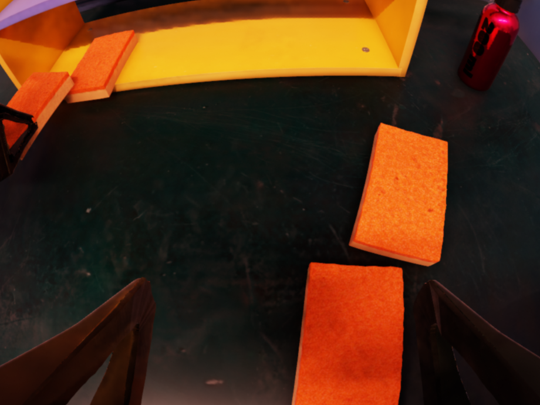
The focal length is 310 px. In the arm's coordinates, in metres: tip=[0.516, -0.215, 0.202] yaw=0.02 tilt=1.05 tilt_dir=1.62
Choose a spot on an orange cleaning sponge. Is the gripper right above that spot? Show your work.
Orange cleaning sponge: at (334, 346)
Going straight down, the gripper lands at: (289, 325)
Error right in the picture ≈ 0.030 m
Error up in the picture ≈ -0.016 m
Picture right, in the arm's axes = (cos(yaw), sin(yaw)) = (cos(0.02), sin(0.02)) = (1.000, 0.020)
Picture up, in the arm's axes = (-sin(yaw), cos(yaw)) = (-0.020, 1.000)
Move = error right × picture right + error up × picture up = 0.030 × (1.000, 0.020) + (-0.016) × (-0.020, 1.000) = (0.030, -0.015) m
New position = tip + move = (0.516, -0.215) + (0.030, -0.015) = (0.546, -0.230) m
Distance to move = √(0.030² + (-0.015)²) = 0.034 m
Lined up (within 0.02 m)? 0.034 ≥ 0.02, so no
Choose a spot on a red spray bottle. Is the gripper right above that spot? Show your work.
Red spray bottle: at (475, 74)
Going straight down, the gripper lands at: (289, 325)
Error right in the picture ≈ 0.222 m
Error up in the picture ≈ 0.245 m
Picture right, in the arm's axes = (cos(yaw), sin(yaw)) = (cos(0.02), sin(0.02)) = (1.000, 0.020)
Picture up, in the arm's axes = (-sin(yaw), cos(yaw)) = (-0.020, 1.000)
Move = error right × picture right + error up × picture up = 0.222 × (1.000, 0.020) + 0.245 × (-0.020, 1.000) = (0.217, 0.249) m
New position = tip + move = (0.516, -0.215) + (0.217, 0.249) = (0.733, 0.034) m
Distance to move = √(0.217² + 0.249²) = 0.330 m
Lined up (within 0.02 m)? 0.330 ≥ 0.02, so no
